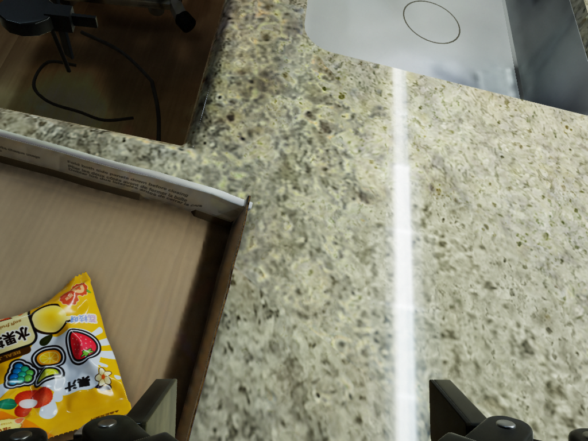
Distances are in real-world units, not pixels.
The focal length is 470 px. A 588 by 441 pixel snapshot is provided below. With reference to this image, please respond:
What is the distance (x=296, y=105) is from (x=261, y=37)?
97 millimetres

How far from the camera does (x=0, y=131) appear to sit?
34.7 centimetres

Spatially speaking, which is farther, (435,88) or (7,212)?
(435,88)

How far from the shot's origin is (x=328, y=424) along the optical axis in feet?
1.105

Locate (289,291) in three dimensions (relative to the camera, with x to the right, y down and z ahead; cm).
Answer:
(-0.4, 5.8, 37.7)

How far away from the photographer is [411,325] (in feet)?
1.268

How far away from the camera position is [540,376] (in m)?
0.390

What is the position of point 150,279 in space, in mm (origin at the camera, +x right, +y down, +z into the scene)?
(-109, 45, 354)

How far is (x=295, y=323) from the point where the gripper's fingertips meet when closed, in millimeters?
191

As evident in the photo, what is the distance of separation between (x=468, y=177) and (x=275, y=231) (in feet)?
0.707

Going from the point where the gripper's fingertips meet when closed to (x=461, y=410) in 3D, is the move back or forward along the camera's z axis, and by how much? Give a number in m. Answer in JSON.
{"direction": "back", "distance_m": 0.042}

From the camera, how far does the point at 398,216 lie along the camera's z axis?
43.5 cm

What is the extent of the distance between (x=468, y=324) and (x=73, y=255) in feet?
1.067

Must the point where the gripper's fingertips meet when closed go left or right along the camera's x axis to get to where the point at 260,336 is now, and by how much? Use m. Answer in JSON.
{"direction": "left", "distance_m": 0.029}

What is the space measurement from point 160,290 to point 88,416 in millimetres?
96

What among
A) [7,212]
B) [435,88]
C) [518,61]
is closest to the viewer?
[7,212]

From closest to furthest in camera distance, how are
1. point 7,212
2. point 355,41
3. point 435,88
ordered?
1. point 7,212
2. point 435,88
3. point 355,41

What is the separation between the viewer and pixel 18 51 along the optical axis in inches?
57.99

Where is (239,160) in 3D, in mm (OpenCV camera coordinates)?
(-50, -55, 426)

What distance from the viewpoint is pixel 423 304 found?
39.8cm

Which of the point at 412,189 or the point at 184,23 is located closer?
the point at 412,189

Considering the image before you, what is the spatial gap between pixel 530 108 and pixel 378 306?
1.094ft

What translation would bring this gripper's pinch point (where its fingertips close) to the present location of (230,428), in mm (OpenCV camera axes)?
(-47, 78, 146)

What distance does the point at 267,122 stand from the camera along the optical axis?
0.454 metres

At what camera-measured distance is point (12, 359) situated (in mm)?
299

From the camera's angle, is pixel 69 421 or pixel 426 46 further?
pixel 426 46

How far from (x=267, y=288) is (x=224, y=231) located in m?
0.060
